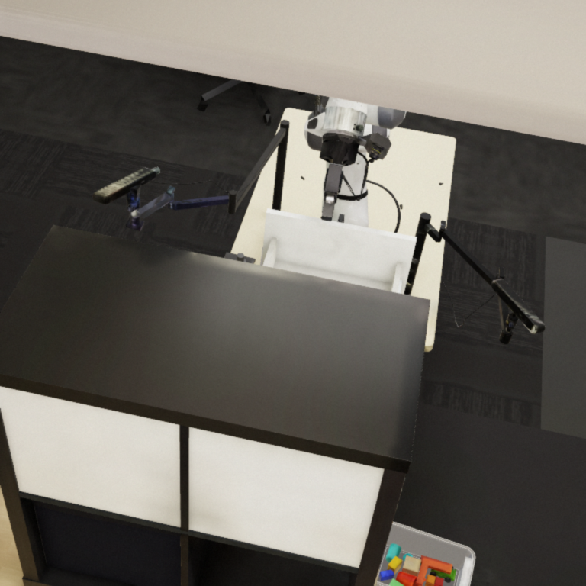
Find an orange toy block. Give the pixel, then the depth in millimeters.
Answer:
(448,568), 3111 millimeters

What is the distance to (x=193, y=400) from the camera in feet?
5.07

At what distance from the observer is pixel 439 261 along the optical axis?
3.08 metres

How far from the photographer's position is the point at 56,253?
1.77 meters

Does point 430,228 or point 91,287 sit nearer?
point 91,287

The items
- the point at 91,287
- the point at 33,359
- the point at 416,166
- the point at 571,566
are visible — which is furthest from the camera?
the point at 416,166

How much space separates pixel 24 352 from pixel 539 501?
2363mm

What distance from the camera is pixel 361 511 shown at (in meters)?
1.63

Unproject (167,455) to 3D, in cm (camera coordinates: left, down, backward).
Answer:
(22.3, 28.8, -162.8)

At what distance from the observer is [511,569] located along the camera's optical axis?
3.18m

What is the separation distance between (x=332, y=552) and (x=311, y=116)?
3.651 ft

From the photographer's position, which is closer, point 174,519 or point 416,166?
point 174,519

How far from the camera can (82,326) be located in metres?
1.65

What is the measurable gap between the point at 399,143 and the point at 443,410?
1.07 metres

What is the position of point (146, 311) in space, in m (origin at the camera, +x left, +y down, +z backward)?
(0.269, 0.034, -1.683)

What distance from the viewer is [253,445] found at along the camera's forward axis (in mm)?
1557

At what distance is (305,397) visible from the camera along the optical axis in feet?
5.14

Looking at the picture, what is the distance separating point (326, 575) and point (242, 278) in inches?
31.19
